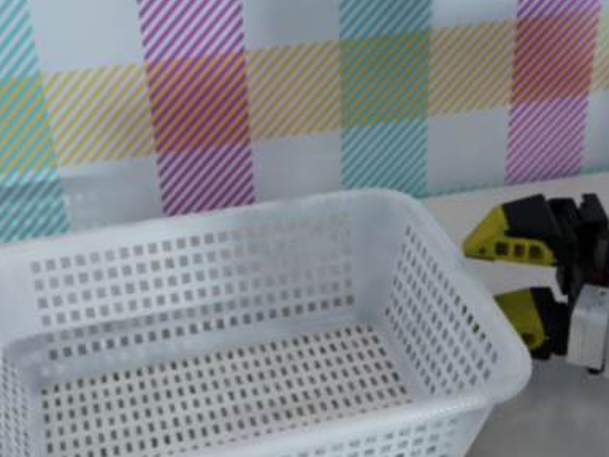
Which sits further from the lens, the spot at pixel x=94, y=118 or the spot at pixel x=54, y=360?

spot at pixel x=94, y=118

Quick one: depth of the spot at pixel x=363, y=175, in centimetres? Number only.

100.5

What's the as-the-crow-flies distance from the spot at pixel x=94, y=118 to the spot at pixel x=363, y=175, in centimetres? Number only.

26.6

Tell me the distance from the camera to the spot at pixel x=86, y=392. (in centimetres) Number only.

76.5

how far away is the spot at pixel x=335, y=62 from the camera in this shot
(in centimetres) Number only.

93.8

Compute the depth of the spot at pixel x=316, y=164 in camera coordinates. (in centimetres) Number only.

98.5

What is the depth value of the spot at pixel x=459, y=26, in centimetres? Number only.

95.2

